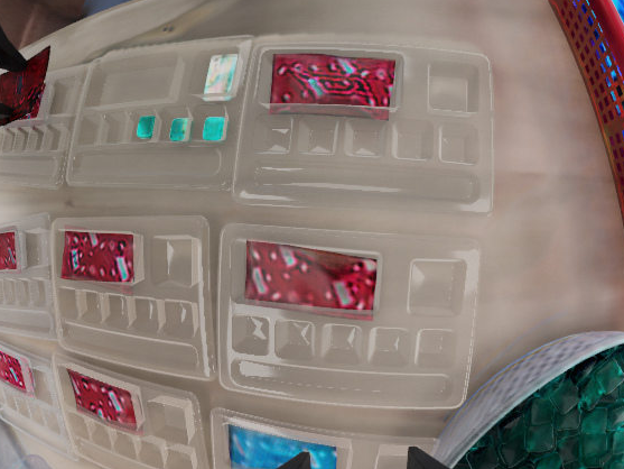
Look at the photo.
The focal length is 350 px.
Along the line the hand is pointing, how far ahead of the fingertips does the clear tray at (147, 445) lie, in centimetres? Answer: around 9.1 cm
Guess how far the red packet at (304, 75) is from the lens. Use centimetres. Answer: around 19.3 cm
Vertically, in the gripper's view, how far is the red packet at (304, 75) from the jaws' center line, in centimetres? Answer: up 17.7 cm
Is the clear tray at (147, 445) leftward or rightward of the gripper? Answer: left
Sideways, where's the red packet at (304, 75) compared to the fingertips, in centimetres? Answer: left 3.3 cm
